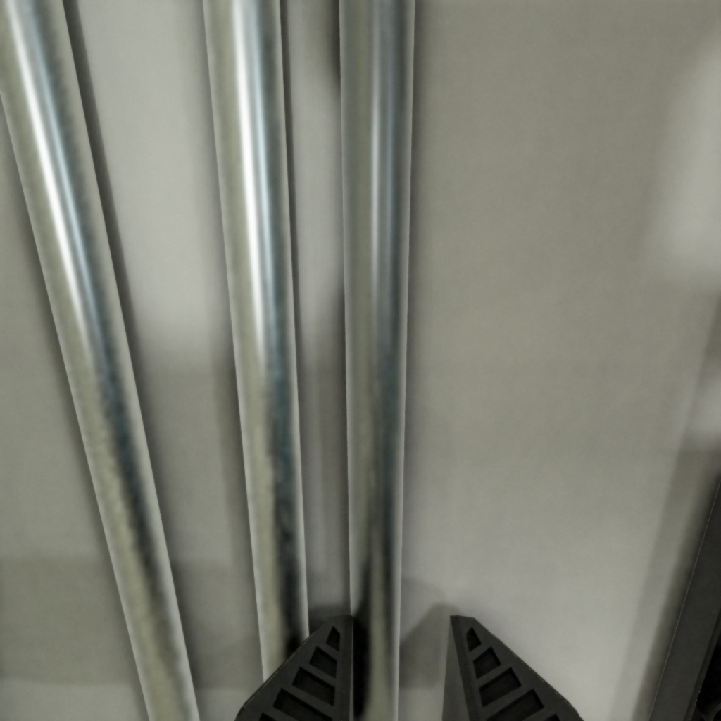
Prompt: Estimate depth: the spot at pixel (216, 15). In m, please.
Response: 0.070 meters.

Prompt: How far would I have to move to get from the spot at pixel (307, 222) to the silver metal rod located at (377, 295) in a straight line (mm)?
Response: 15 millimeters.

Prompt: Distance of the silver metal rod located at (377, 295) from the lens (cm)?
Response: 8.3 centimeters.

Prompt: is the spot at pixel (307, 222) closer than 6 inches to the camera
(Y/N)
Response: Y.

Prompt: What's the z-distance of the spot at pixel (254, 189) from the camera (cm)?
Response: 7.7 centimeters.

